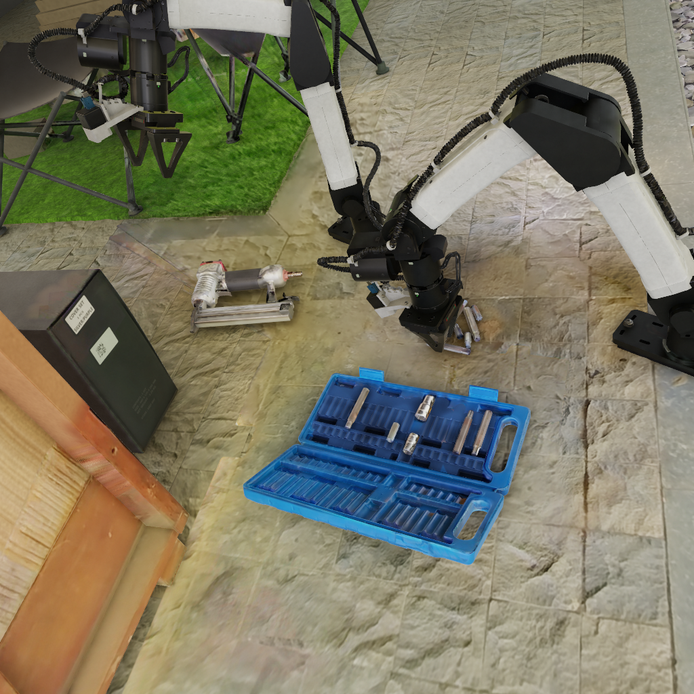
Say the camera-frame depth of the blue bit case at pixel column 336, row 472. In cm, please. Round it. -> 87 cm
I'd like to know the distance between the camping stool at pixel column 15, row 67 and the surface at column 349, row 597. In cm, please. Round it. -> 173 cm
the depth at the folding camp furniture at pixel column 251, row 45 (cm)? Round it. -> 148 cm
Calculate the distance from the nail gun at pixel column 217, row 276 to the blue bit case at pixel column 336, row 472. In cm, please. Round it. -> 56 cm
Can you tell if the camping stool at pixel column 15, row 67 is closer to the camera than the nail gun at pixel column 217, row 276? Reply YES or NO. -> NO
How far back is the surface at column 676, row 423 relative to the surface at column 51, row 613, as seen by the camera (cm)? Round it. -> 12 cm
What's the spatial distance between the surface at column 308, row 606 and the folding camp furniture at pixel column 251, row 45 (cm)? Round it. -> 126 cm
